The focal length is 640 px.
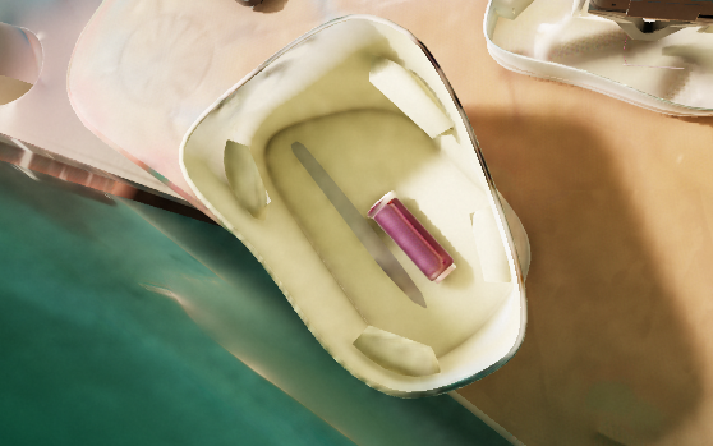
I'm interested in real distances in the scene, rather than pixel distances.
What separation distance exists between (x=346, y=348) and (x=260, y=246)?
0.219ft

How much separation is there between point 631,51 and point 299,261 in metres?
0.251

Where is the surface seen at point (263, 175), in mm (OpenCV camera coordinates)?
(-61, -31, 415)

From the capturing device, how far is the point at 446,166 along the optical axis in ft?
1.350

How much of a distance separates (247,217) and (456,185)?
0.142 metres

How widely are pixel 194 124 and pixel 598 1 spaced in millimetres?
206

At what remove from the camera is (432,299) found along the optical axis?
1.327 feet

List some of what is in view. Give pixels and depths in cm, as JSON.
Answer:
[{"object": "beige sewing case", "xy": [350, 106], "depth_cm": 42.2}, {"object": "purple thread spool", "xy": [395, 225], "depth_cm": 39.2}]

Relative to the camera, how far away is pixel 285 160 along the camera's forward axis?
1.401ft

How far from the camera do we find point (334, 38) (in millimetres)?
325

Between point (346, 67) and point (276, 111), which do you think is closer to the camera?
point (346, 67)

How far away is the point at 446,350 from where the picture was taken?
399mm

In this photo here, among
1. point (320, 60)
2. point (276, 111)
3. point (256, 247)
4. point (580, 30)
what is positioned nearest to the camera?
point (256, 247)

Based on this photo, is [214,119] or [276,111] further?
[276,111]

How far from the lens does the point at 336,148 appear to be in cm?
42.3

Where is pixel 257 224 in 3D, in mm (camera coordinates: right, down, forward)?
(-54, 0, 347)

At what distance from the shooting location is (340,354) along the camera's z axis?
30.3 cm

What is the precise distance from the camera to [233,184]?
1.143ft
